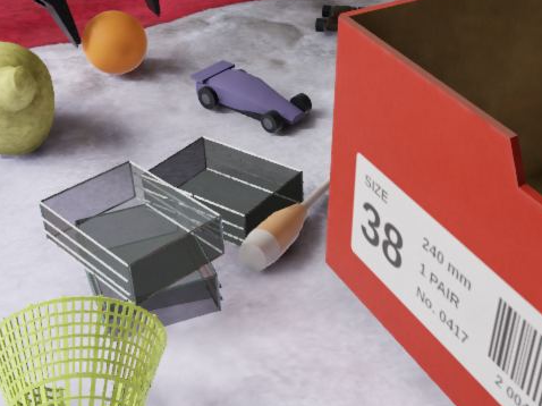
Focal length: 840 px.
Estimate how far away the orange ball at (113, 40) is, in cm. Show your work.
Physical size ≈ 3.9 cm
Endpoints: (91, 19), (138, 65)
Apparent size = sqrt((138 - 91)^2 + (65 - 19)^2) = 66 px
Depth = focal length * physical size / apparent size = 840 * 3.9 / 66 = 49.6 cm
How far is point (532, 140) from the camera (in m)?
0.387
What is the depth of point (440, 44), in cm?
32.0
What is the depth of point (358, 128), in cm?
29.7
